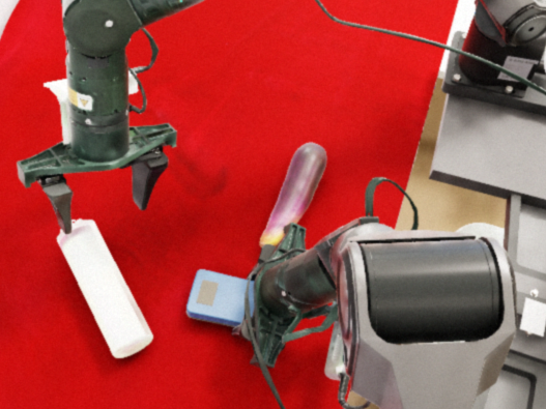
What's the distance to the white cylinder at x=94, y=274 from the camera position?
[A] 87.1cm [B] 143.9cm
[A]

Does the purple eggplant at x=296, y=186 fall at a range of less than 51cm from the camera?
[A] Yes [B] No
[B]

what depth is point x=198, y=305 at
[A] 254.4cm [B] 178.6cm [C] 125.4cm [D] 88.1cm
[D]

Would you say point x=509, y=386 is behind point x=239, y=28, depth-wise, from the camera's view?
[A] Yes [B] No
[B]

how far away is point x=372, y=25 from the camera in this shot
[A] 58.5cm [B] 16.3cm [C] 30.8cm [D] 110.8cm
[D]

